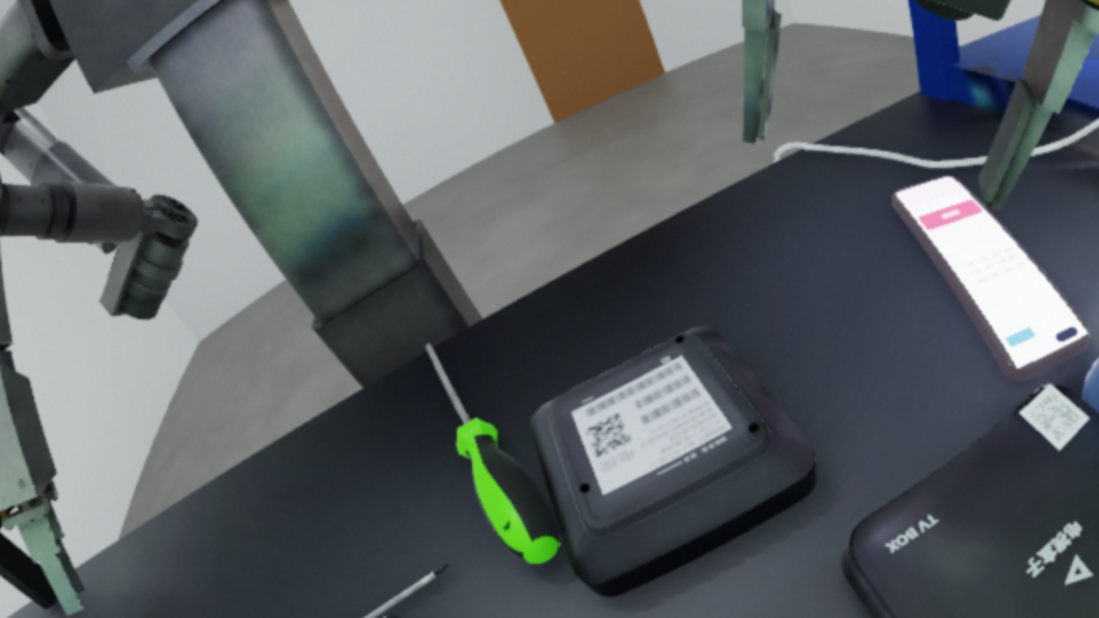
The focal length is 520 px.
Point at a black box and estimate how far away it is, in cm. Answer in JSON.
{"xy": [646, 474], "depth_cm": 20.1}
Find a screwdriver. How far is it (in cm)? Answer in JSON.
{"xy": [503, 500], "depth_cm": 21.9}
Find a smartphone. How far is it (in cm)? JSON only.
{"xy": [1023, 309], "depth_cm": 20.9}
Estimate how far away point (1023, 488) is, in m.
0.129
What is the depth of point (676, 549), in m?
0.186
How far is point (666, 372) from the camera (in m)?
0.239
